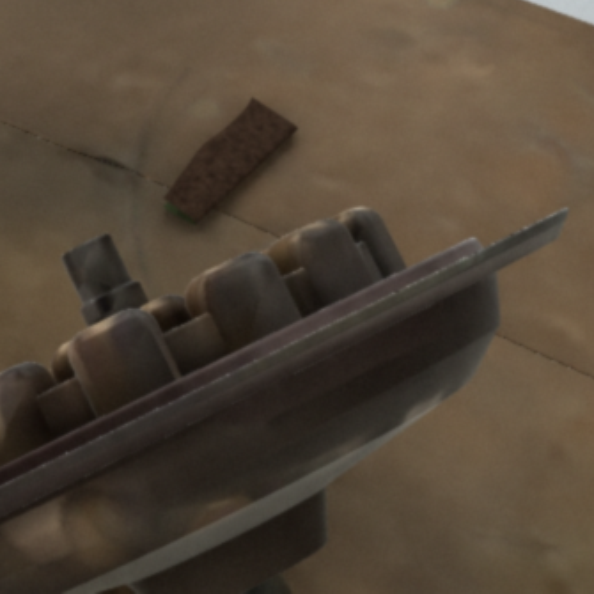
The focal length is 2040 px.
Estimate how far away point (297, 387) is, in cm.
43.6
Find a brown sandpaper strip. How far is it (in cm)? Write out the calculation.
Pixel: (222, 178)
Endpoints: (205, 141), (242, 180)
Apparent size = √((242 − 205)² + (180 − 141)²) = 54 px
Actual size ≈ 2.0 cm
Depth = focal length × actual size ÷ apparent size = 2040 × 2.0 ÷ 54 = 75.6 cm
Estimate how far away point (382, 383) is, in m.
0.447
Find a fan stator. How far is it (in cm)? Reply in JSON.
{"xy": [281, 406], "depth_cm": 43.5}
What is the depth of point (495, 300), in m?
0.492
